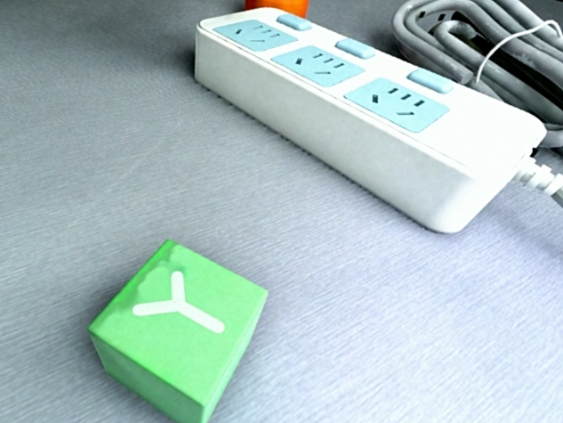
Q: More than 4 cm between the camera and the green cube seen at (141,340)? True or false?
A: true
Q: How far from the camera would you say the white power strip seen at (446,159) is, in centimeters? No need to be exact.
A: 13 cm
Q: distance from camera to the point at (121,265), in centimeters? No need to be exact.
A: 11 cm
